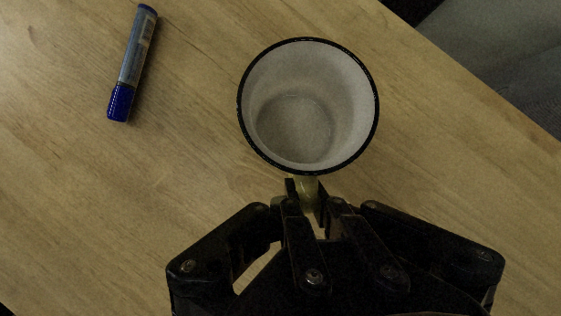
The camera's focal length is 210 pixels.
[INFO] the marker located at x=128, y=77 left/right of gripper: left
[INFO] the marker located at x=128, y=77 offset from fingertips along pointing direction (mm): 77
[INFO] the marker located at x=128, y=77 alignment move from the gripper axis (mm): left: 169 / up: 93
